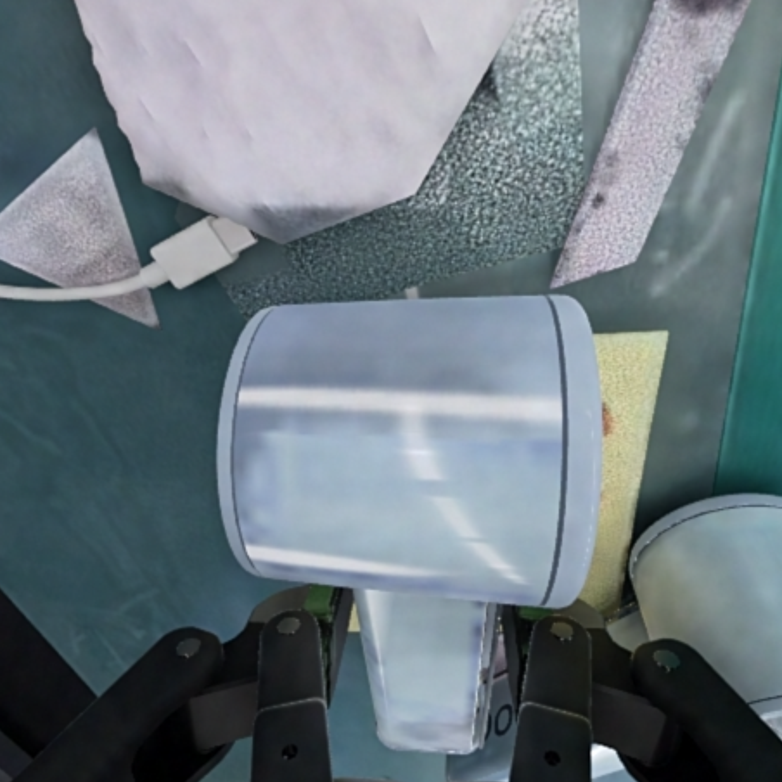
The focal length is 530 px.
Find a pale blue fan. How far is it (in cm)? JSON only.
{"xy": [497, 412], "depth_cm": 7.9}
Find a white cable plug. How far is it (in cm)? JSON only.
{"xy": [211, 248], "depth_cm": 12.2}
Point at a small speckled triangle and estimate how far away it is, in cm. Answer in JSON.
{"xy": [54, 236], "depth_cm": 12.7}
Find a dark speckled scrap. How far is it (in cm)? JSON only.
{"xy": [454, 225], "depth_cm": 12.3}
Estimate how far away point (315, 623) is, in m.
0.111
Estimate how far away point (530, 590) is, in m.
0.087
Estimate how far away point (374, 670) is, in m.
0.143
